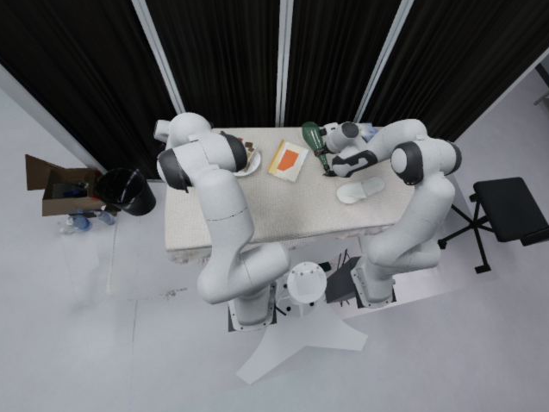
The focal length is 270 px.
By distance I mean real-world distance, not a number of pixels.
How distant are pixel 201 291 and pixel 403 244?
57.1 cm

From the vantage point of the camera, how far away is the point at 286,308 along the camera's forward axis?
175.3cm

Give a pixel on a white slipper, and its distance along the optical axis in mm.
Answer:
(345,190), 1321 mm

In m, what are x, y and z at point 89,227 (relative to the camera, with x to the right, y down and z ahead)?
(-1.075, 0.119, 1.968)

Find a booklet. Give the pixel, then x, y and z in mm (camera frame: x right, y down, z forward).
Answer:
(293, 176), at (93, -144, 1345)

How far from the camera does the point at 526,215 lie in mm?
1525

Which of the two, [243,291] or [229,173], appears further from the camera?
[243,291]

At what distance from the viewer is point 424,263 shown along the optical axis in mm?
810

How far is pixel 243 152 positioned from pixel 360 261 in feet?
2.27

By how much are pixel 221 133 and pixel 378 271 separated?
27.84 inches

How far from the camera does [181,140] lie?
792 mm

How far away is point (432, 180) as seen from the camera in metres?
0.66

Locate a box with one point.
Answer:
[87,190]

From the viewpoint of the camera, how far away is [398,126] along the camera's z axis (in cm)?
75.1

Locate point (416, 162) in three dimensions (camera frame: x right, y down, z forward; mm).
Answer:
(361, -111, 643)

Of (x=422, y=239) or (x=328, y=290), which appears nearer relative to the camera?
(x=422, y=239)

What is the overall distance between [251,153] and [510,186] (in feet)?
5.82

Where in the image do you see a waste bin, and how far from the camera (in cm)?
[131,183], 199.5 cm

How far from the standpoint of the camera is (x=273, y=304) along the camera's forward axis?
110.7 cm

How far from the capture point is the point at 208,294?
773 mm

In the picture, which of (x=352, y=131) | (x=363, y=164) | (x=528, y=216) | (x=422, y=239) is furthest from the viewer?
(x=528, y=216)
